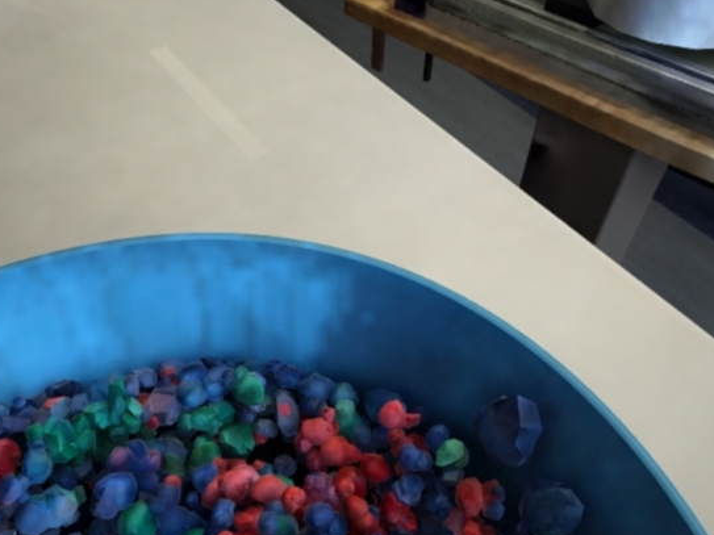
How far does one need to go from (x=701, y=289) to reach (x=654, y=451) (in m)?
1.412

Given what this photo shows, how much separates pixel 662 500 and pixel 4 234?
0.739 ft

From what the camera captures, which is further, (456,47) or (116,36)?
(456,47)

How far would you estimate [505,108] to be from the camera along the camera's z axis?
6.193 feet

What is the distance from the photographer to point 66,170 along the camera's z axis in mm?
254

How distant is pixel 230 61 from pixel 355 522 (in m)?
0.257

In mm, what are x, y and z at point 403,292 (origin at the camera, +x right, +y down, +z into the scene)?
(10, 5, 132)

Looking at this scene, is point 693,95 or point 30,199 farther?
point 693,95

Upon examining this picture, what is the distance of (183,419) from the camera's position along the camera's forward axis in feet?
0.459

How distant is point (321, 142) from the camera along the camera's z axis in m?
0.274

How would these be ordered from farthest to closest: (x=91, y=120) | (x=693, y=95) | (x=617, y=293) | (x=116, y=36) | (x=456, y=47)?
(x=456, y=47) > (x=693, y=95) > (x=116, y=36) > (x=91, y=120) > (x=617, y=293)

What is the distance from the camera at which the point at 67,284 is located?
0.134m

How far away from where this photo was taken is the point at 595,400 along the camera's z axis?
11.0 cm

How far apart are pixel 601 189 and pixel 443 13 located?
0.239m

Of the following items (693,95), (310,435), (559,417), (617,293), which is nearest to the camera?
(559,417)

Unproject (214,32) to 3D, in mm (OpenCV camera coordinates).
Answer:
(-77, -128, 339)

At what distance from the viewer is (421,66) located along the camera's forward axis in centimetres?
203.9

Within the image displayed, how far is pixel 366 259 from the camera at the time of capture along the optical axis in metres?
0.132

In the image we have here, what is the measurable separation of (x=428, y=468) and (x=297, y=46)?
0.262 metres

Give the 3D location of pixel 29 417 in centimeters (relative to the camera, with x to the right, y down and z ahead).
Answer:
(-7.2, 3.3, 13.6)

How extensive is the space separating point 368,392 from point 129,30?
0.279 meters

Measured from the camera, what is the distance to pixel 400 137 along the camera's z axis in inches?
10.99

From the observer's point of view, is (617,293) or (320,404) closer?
(320,404)
